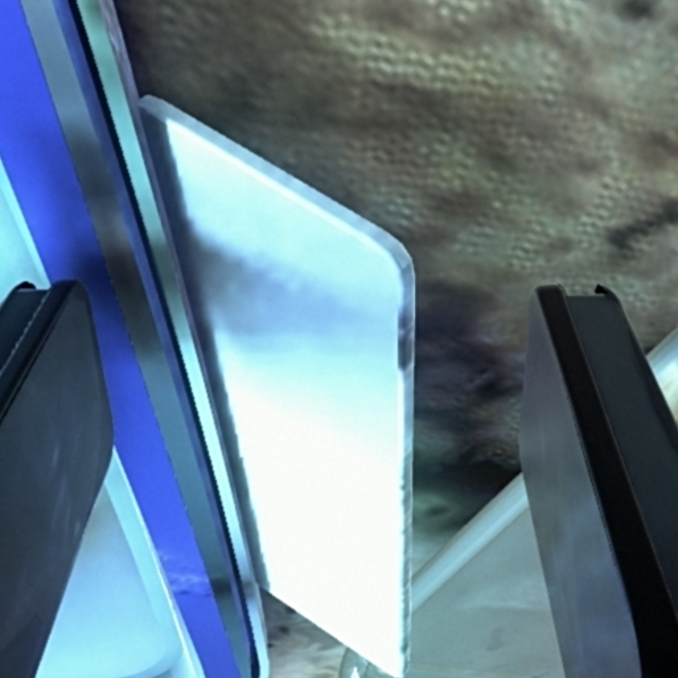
Prompt: How far does the spot at column 82, row 387 lie from the point of view of this shot?
Response: 77 mm

Prompt: I'd like the distance from the camera to the spot at column 636, row 488.
Response: 52 mm

Prompt: Camera distance of the spot at column 298, row 264?
Response: 73 mm

Prompt: what is distance of the spot at column 29, row 259 to the camera
Response: 87 mm

Prompt: Could you work out the distance between the spot at column 298, row 264 and the spot at column 82, row 387?
Response: 22 mm

Prompt: which is nearer, the spot at column 167, row 420 or the spot at column 267, row 261
Response: the spot at column 267, row 261

Prompt: From where this photo was taken, how far away is the spot at column 95, row 295?
Response: 82 mm

